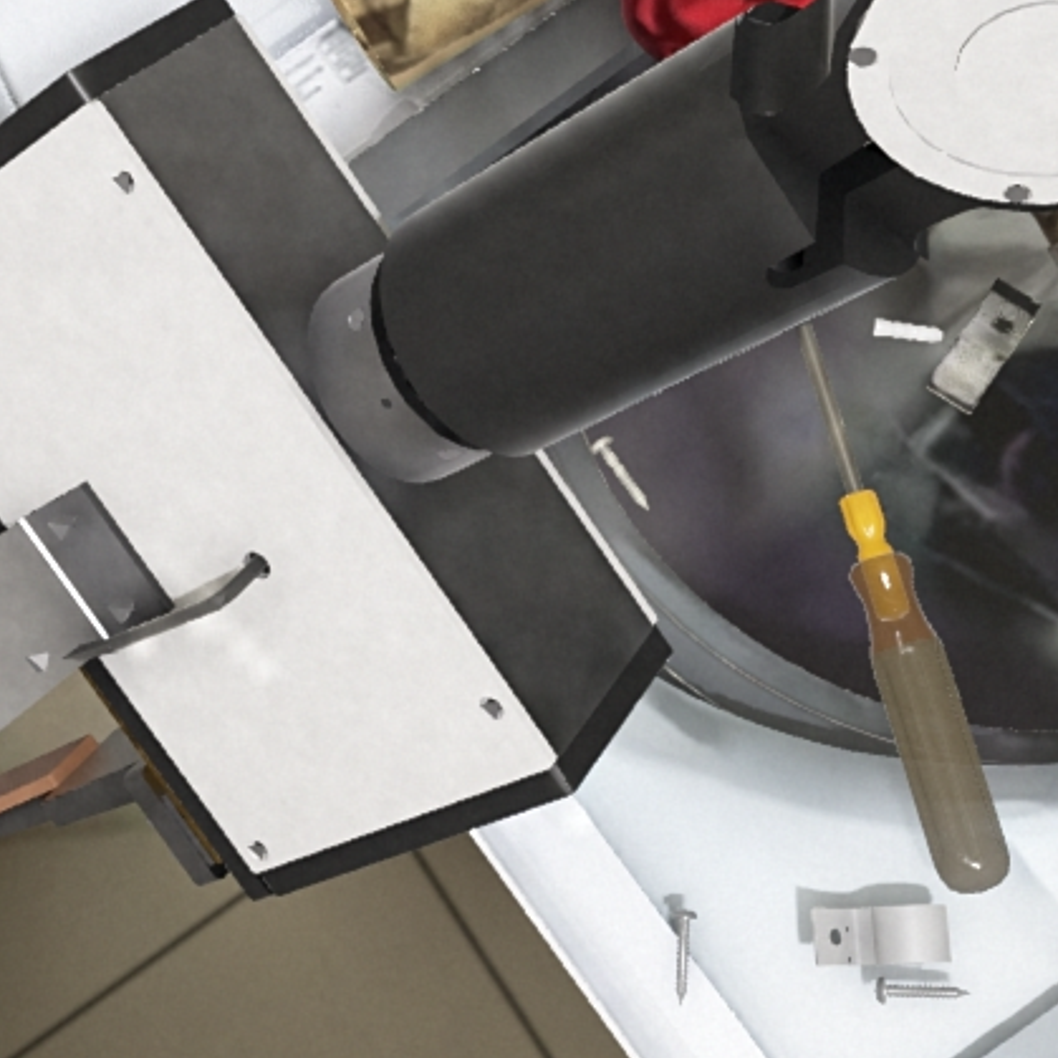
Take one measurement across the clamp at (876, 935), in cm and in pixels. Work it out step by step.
True size ≈ 4.2 cm
Endpoints: (813, 939), (949, 932)
Size in pixels = √((949 - 813)² + (939 - 932)²) = 136 px
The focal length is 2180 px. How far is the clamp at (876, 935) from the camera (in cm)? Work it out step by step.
Distance = focal length × true size / size in pixels = 2180 × 4.2 / 136 = 67.3 cm
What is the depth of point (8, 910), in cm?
166.9
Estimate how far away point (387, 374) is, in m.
0.340
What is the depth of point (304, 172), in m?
0.369
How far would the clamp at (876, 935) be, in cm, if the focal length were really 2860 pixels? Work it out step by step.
Distance = focal length × true size / size in pixels = 2860 × 4.2 / 136 = 88.3 cm
